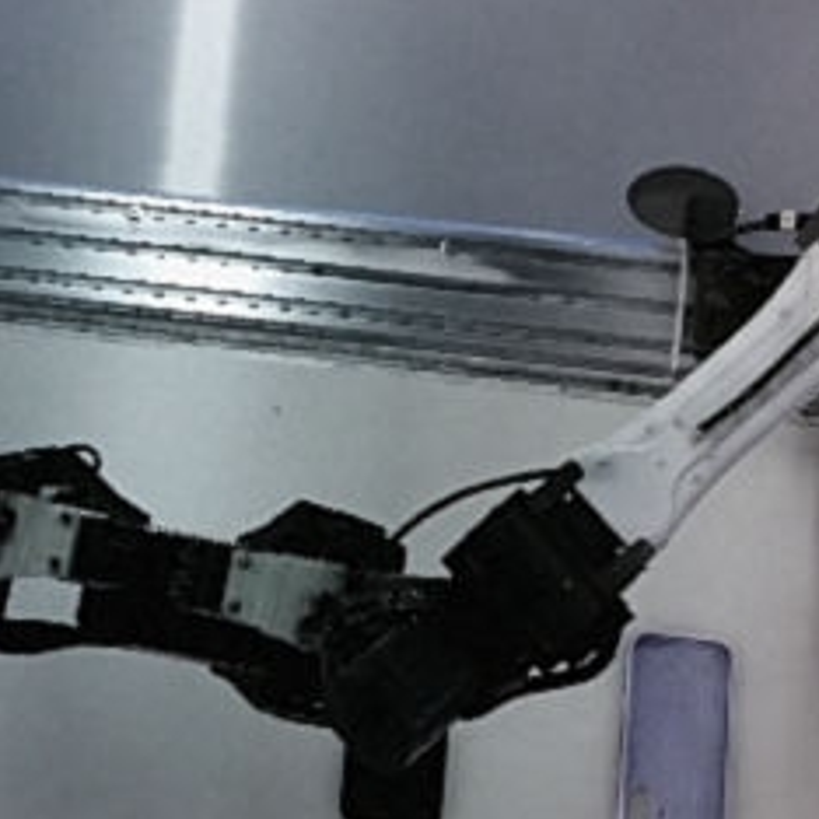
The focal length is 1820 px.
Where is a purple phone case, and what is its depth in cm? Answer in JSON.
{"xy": [677, 768], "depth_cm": 128.7}
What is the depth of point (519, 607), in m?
0.908
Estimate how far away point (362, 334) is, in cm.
135.8
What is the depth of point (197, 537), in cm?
109.9
